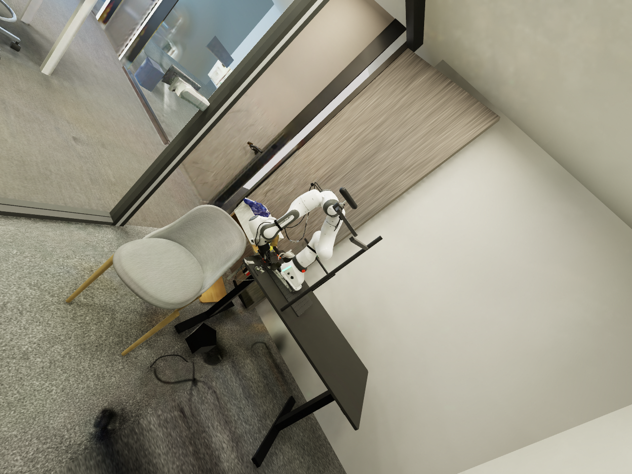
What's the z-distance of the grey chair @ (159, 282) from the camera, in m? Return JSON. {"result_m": 1.31}
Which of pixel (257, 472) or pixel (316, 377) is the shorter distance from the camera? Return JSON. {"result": "pixel (257, 472)"}
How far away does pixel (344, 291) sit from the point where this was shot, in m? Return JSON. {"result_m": 2.28}
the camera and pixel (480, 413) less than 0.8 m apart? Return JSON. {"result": false}
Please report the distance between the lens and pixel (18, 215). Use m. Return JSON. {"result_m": 1.43}
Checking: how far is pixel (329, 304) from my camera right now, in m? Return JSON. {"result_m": 2.33}
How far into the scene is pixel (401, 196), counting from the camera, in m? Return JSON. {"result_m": 2.15}
